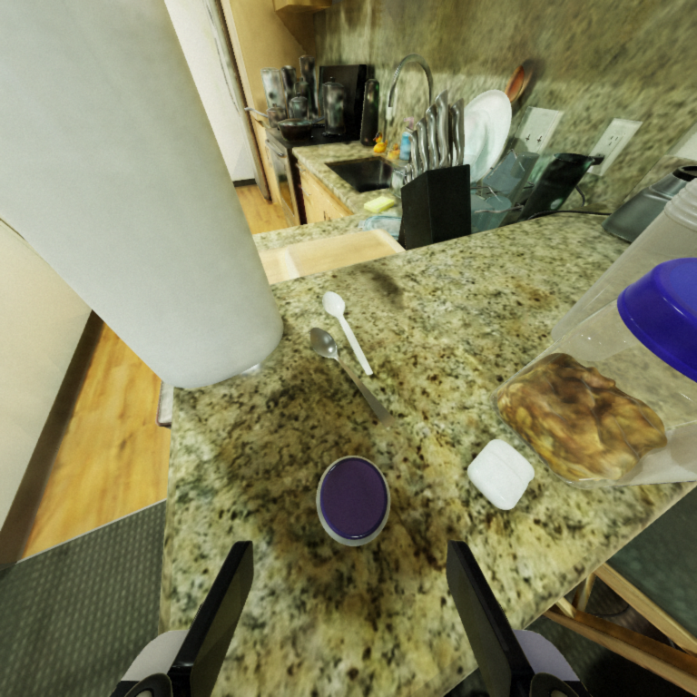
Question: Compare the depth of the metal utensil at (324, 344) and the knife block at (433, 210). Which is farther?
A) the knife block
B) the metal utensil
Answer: A) the knife block

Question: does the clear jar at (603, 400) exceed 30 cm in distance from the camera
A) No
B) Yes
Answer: A) No

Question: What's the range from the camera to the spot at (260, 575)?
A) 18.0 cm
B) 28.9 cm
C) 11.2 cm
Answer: A) 18.0 cm

